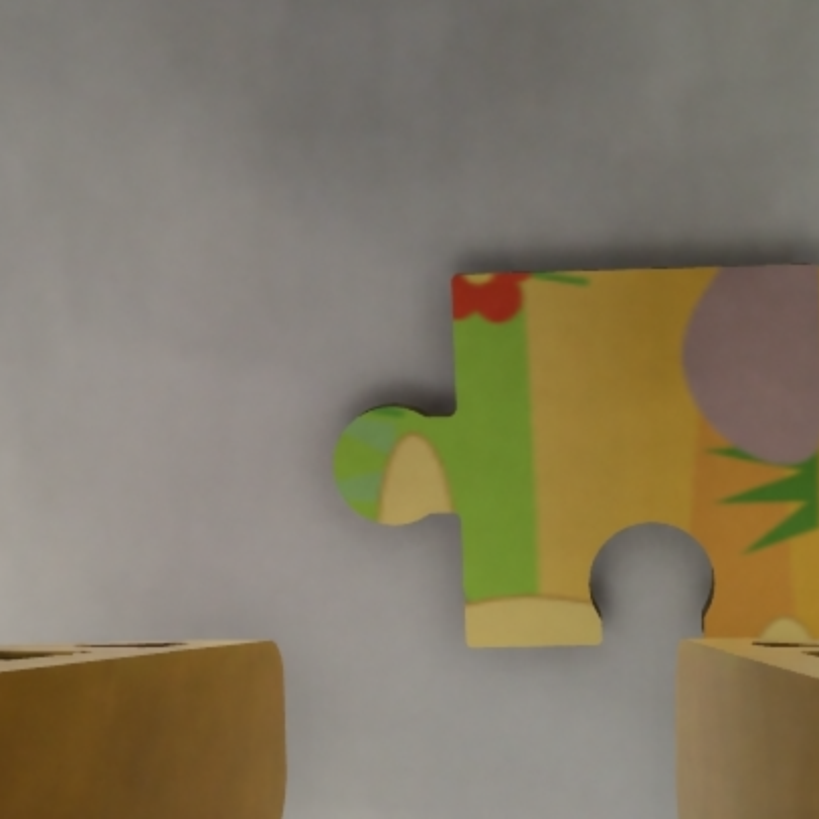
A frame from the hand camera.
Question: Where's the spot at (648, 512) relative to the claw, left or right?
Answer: right

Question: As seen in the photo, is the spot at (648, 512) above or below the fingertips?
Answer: above

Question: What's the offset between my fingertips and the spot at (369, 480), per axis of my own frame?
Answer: left 1.5 cm, up 0.8 cm, forward 3.9 cm

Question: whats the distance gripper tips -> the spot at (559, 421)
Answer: 4.2 cm

